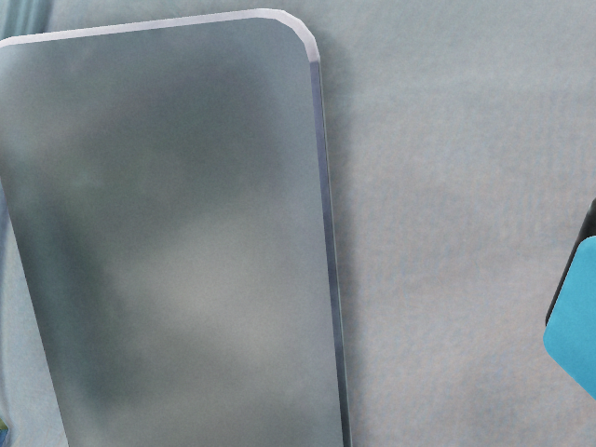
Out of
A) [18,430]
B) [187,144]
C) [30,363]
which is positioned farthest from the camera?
[18,430]

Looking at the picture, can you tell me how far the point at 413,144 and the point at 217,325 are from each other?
61 millimetres

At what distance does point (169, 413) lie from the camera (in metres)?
0.160

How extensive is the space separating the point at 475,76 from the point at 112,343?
0.105 meters

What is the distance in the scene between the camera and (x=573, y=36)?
13.7 centimetres

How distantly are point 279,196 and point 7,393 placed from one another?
0.116m

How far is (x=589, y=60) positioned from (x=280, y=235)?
2.96 inches

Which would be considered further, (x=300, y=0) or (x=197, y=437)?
(x=197, y=437)

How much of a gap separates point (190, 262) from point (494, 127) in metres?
0.074

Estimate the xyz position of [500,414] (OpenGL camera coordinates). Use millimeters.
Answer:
(52, -50, -167)

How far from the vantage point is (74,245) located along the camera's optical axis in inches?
5.79

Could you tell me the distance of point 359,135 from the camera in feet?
0.467

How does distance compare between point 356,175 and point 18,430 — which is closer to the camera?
point 356,175

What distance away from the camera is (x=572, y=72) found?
0.138m

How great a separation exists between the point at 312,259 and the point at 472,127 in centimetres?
4.5

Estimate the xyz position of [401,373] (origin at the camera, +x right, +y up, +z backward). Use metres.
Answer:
(0.026, -0.038, -0.162)

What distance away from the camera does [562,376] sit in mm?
162

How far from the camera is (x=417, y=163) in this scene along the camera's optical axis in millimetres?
143

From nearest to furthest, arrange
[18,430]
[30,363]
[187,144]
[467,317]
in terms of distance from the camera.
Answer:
[187,144], [467,317], [30,363], [18,430]

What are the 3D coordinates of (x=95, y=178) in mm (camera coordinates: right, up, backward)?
(-45, 10, -141)

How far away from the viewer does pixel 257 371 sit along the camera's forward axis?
5.99 inches

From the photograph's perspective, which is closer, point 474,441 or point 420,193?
point 420,193

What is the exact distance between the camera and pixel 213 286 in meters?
0.146
